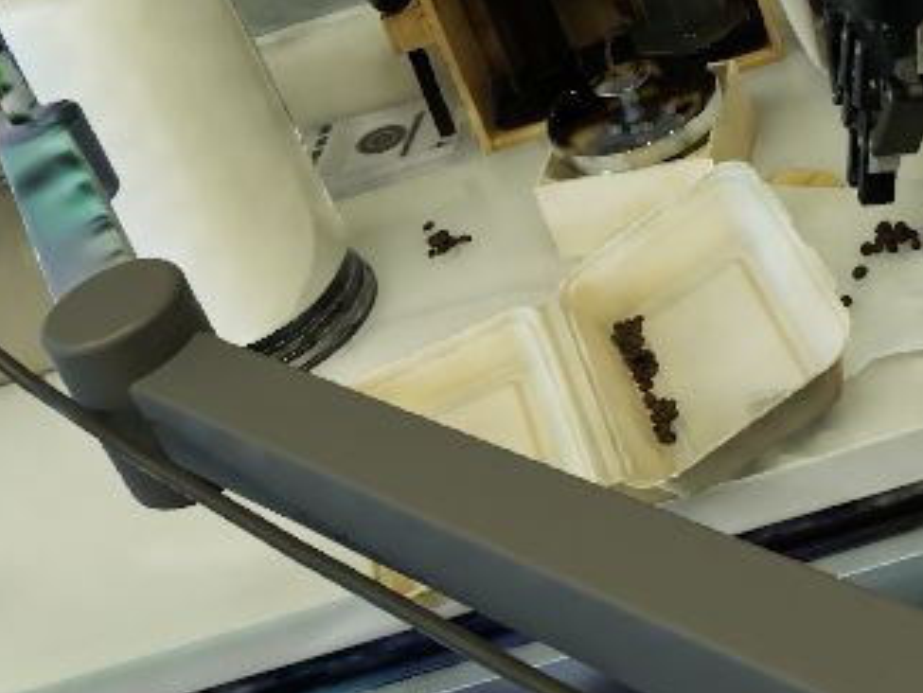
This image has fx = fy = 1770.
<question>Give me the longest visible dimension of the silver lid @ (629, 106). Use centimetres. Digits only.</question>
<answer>12.4</answer>
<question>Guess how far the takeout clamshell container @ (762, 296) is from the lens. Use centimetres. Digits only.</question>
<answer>110.6</answer>
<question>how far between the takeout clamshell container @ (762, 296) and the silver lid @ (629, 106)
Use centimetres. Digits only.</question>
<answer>20.4</answer>
